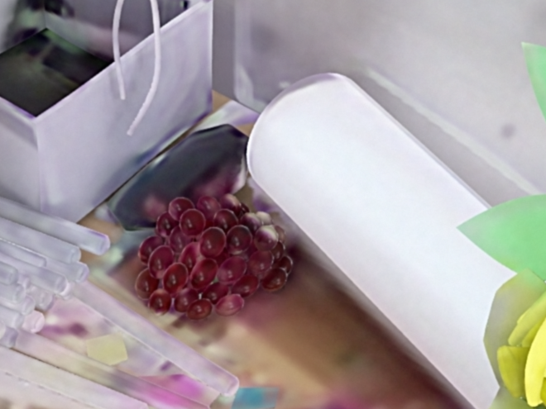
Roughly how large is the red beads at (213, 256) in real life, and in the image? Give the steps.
Actual span: about 4.9 cm
Edge pixels: (141, 262), (283, 252)
Span in pixels = sqrt((283 - 141)^2 + (262 - 252)^2) = 142 px
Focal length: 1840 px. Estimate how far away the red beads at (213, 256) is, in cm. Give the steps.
Distance = focal length * actual span / span in pixels = 1840 * 4.9 / 142 = 63.5 cm
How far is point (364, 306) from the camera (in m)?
0.625
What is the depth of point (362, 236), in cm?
59.6
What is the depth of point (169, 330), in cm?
60.9
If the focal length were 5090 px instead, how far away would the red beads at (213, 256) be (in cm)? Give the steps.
Distance = focal length * actual span / span in pixels = 5090 * 4.9 / 142 = 175.6 cm
